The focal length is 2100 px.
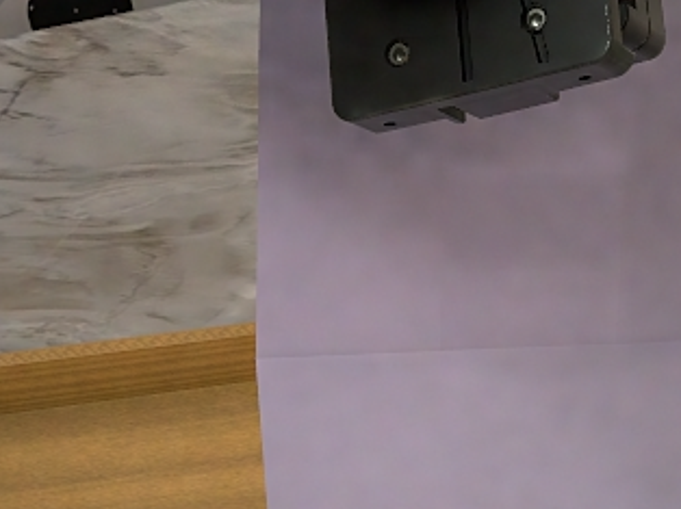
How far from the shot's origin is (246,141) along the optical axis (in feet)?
2.829

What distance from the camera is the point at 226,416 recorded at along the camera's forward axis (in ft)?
2.146

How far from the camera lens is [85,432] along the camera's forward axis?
25.31 inches

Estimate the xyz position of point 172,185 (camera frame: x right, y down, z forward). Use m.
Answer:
(-0.065, -0.027, 0.822)

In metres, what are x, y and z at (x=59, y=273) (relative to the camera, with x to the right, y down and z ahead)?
(-0.099, 0.007, 0.752)

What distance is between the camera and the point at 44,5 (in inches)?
41.02

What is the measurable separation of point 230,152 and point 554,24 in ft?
1.442

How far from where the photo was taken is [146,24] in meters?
0.975

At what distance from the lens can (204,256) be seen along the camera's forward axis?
0.769 metres

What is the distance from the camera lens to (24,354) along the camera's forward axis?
25.58 inches

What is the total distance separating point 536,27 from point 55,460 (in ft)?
0.858

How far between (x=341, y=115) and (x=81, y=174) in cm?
39.6

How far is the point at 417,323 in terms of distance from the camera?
1.742 feet
